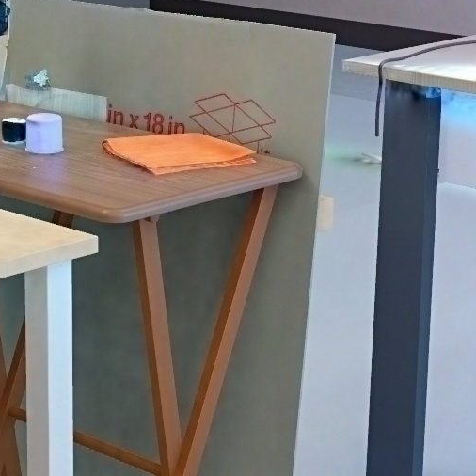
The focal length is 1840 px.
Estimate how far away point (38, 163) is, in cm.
231.8
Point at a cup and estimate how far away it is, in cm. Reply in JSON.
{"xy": [44, 128], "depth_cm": 235.3}
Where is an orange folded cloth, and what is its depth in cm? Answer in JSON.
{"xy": [190, 146], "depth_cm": 236.2}
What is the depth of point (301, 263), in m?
2.315
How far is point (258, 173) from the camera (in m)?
2.245
